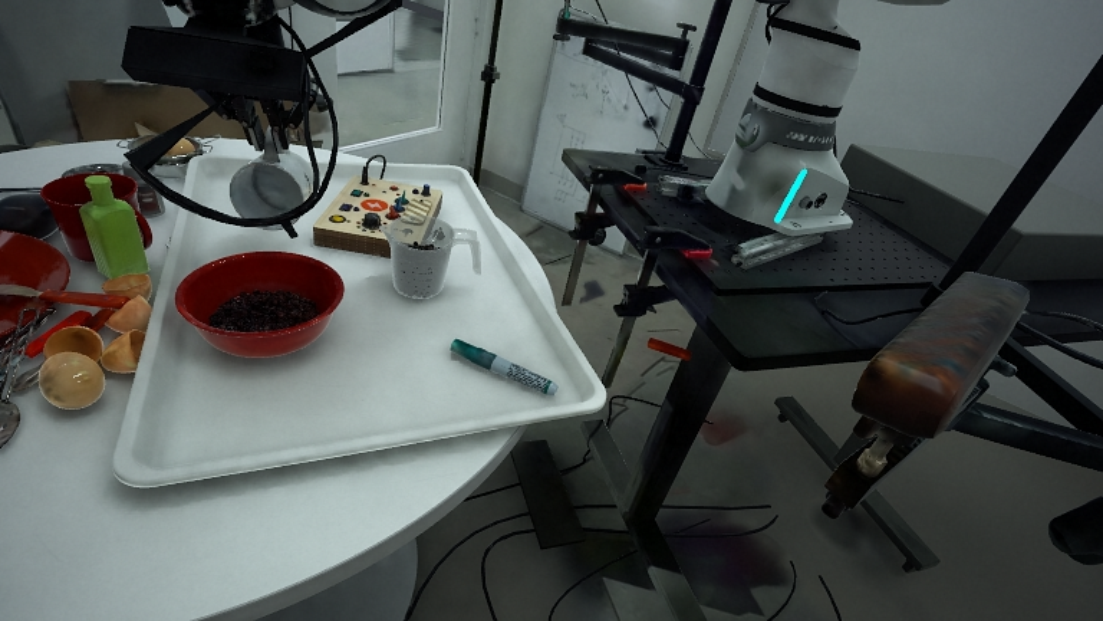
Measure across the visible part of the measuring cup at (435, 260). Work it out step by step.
Real span ~ 10.0 cm
Endpoints: (424, 215), (442, 288)
Span in pixels = sqrt((442 - 424)**2 + (288 - 215)**2) = 75 px
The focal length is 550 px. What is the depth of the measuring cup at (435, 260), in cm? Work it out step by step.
Distance = focal length * real span / span in pixels = 550 * 10.0 / 75 = 73.3 cm
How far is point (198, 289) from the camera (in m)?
0.60
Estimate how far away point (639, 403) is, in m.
1.75
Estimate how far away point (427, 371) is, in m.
0.62
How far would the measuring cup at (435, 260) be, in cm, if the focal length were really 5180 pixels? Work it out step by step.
Distance = focal length * real span / span in pixels = 5180 * 10.0 / 75 = 690.7 cm
